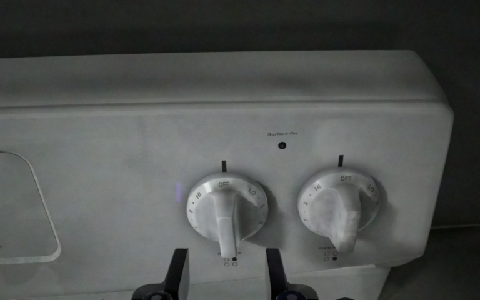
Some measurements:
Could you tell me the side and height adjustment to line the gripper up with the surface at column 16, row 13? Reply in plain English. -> Move the gripper 14 centimetres to the left and 13 centimetres up.
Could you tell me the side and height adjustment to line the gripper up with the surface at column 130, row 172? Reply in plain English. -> Move the gripper 6 centimetres to the left and 3 centimetres up.
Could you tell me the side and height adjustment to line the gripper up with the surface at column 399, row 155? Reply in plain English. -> Move the gripper 11 centimetres to the right and 4 centimetres up.
